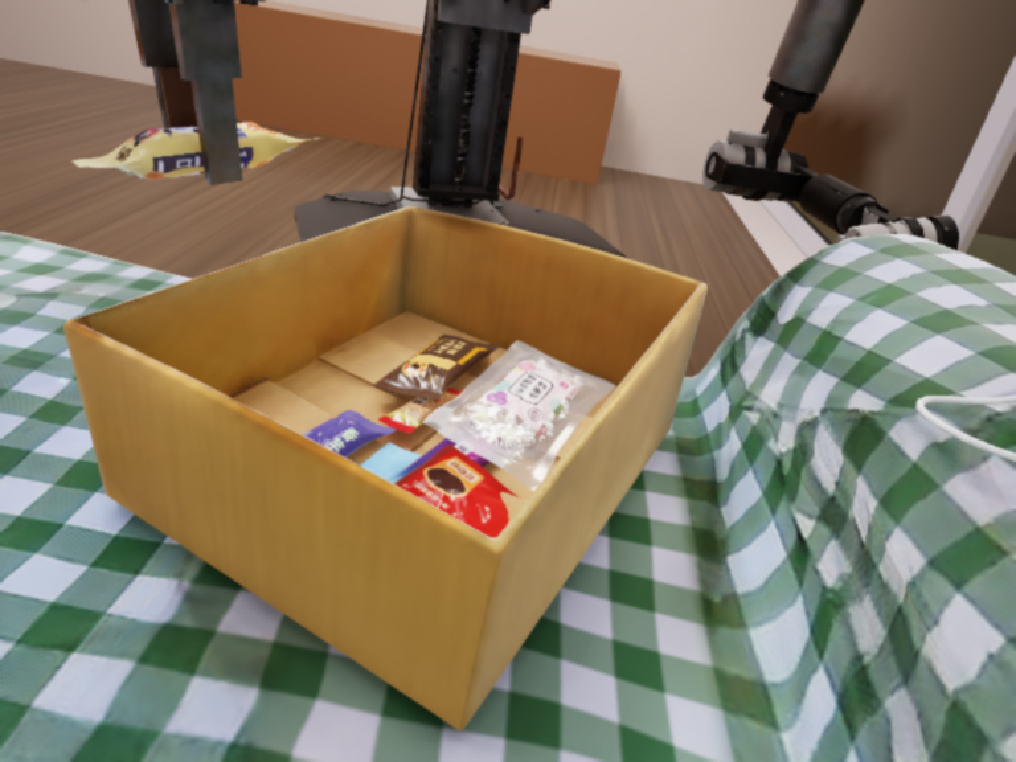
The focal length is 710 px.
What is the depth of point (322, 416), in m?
0.481
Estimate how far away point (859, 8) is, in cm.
97.4
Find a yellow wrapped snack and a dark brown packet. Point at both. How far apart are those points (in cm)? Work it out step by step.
Yellow wrapped snack: at (160, 151), depth ~ 32.7 cm
Dark brown packet: at (446, 352), depth ~ 54.3 cm
Difference across the image ~ 14.1 cm
Depth difference = 54.3 - 32.7 = 21.6 cm
Total distance = sqrt(difference across the image**2 + depth difference**2) = sqrt(14.1**2 + 21.6**2) = 25.8 cm
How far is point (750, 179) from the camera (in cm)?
110.0
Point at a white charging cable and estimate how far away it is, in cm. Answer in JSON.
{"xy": [931, 420], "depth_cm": 31.6}
